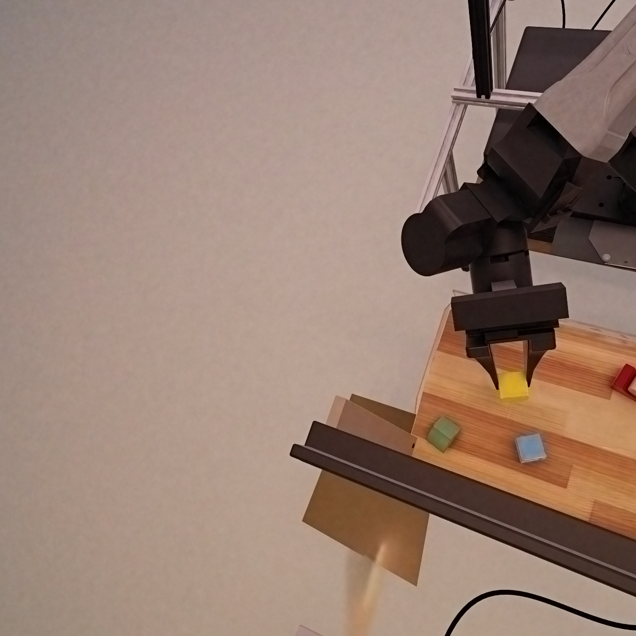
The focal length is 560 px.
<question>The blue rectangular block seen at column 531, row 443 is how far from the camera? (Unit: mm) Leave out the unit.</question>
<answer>629</answer>
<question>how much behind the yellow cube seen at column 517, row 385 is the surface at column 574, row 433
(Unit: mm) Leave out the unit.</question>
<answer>90</answer>
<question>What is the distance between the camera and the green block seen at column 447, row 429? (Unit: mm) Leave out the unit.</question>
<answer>723</answer>
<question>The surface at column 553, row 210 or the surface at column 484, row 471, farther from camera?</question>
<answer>surface at column 484, row 471</answer>
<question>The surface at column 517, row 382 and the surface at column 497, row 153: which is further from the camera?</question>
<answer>surface at column 517, row 382</answer>
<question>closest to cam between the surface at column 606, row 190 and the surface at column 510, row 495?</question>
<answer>surface at column 510, row 495</answer>
